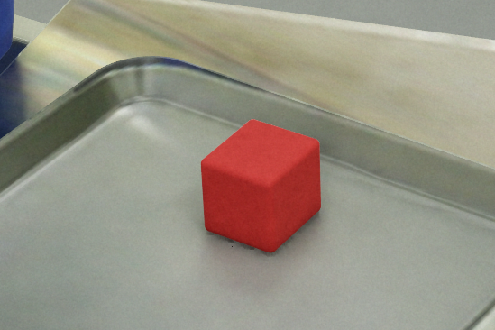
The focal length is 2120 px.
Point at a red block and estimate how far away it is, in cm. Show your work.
Position in the image: (268, 209)
Opposite edges: (241, 242), (280, 127)
Apparent span = √((280 − 241)² + (242 − 127)²) = 121 px
Physical span ≈ 5.2 cm
Distance from the camera = focal length × physical span ÷ apparent span = 2120 × 5.2 ÷ 121 = 91.1 cm
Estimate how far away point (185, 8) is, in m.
1.069
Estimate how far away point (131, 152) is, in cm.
96.0
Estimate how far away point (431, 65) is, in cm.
101.1
